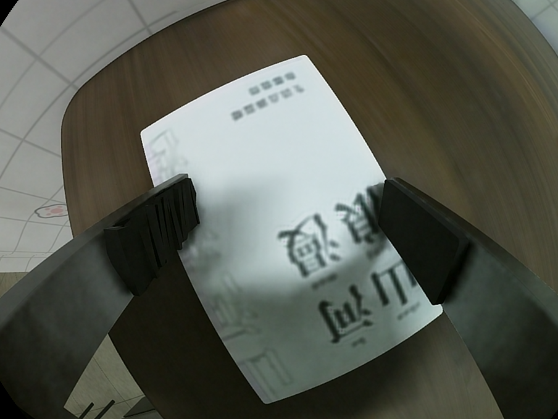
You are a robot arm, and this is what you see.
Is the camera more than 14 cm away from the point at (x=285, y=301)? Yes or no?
no

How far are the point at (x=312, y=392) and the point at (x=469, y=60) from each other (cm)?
roughly 22.1 cm

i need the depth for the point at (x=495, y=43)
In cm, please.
roughly 10.2 cm

